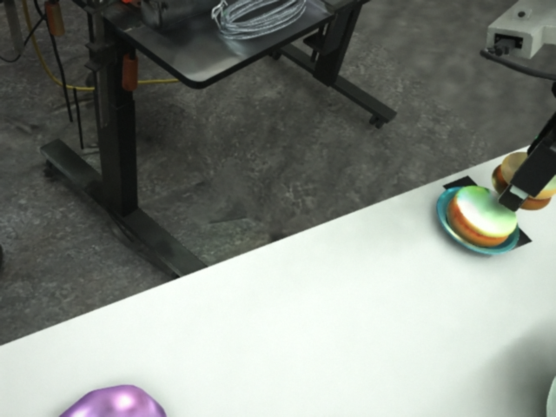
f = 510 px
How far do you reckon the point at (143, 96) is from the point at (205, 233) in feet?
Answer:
2.0 ft.
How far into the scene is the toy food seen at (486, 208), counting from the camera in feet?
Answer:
1.8 ft.
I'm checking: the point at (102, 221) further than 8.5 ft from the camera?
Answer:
No.
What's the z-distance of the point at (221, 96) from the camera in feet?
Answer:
6.1 ft.
